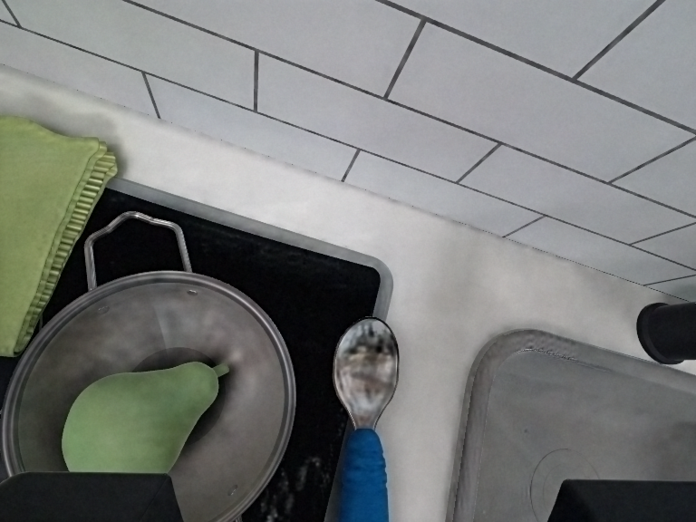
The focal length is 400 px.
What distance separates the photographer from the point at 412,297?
211 mm

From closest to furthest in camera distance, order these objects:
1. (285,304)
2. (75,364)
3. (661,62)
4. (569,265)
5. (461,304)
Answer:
(661,62) → (75,364) → (285,304) → (461,304) → (569,265)

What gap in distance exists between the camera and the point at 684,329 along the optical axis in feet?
0.698

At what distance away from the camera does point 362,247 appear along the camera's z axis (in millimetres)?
211

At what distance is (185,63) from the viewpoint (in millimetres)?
160

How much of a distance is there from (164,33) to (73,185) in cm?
7.8

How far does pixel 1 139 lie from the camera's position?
0.573ft

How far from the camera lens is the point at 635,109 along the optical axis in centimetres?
12.7

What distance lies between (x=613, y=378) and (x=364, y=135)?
0.200 meters

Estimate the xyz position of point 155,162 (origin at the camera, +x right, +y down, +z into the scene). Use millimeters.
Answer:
(-94, -48, 197)

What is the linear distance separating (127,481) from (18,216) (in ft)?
0.564

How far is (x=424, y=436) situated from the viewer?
0.194 m

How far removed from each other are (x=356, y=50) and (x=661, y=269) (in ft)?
0.672

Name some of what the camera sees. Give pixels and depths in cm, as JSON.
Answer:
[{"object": "spoon", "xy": [356, 359], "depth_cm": 18.9}, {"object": "green pear", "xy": [99, 437], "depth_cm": 12.5}]

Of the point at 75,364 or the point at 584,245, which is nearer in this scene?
the point at 75,364

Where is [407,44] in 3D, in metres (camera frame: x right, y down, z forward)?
(0.018, -0.067, 0.125)

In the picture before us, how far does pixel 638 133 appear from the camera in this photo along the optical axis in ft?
0.446
